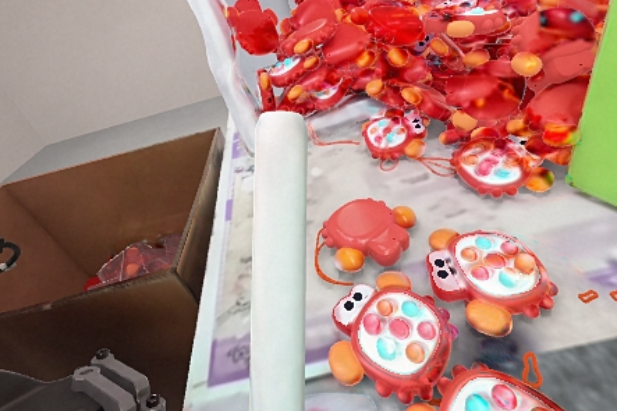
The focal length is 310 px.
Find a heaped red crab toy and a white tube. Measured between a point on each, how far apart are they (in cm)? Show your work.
Heaped red crab toy: at (482, 85), depth ≈ 43.3 cm
White tube: at (287, 218), depth ≈ 8.4 cm
Offset across the image ≈ 30.5 cm
Depth offset = 43.3 − 8.4 = 34.9 cm
Total distance = √(offset across the image² + depth offset²) = √(30.5² + 34.9²) = 46.3 cm
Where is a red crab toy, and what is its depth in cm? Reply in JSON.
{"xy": [490, 269], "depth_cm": 28.3}
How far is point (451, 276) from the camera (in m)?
0.291
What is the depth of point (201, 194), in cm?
50.3
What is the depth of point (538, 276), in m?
0.267
